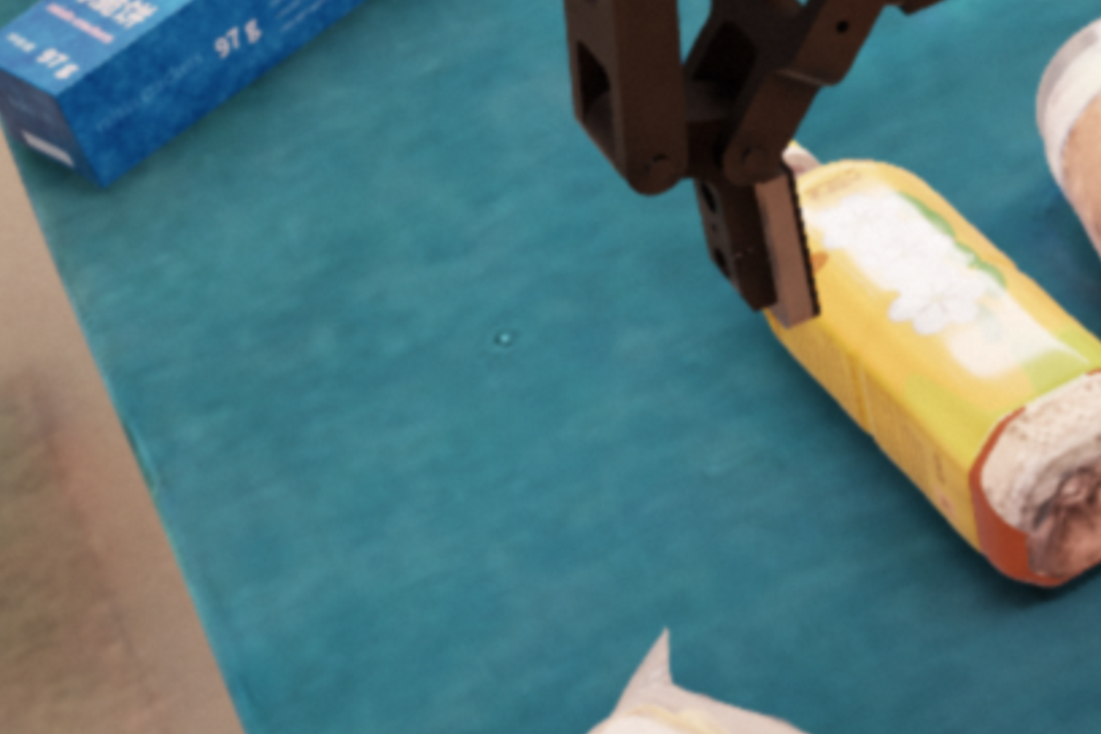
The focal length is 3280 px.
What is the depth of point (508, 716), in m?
0.97
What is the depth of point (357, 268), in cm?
113.2
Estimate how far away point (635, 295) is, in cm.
110.0
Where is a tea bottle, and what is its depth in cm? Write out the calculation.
Location: (1078, 495)
Opposite edges: (874, 434), (1030, 278)
Size in pixels = √((1030 − 874)² + (434 − 278)²) = 221 px
True size ≈ 6.7 cm
Depth = focal length × true size / size in pixels = 3280 × 6.7 / 221 = 99.4 cm
